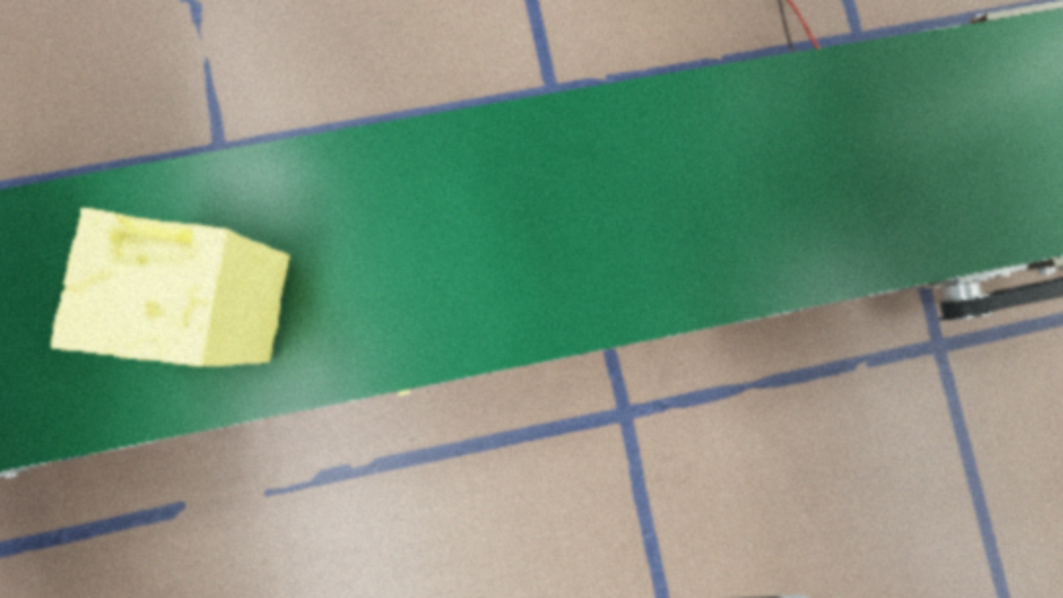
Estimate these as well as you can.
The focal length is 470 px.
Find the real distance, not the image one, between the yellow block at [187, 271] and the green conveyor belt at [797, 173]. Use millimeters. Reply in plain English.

About 318mm.

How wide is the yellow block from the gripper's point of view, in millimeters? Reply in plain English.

The yellow block: about 58mm.

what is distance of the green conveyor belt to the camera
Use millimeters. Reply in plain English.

The depth is 274mm.

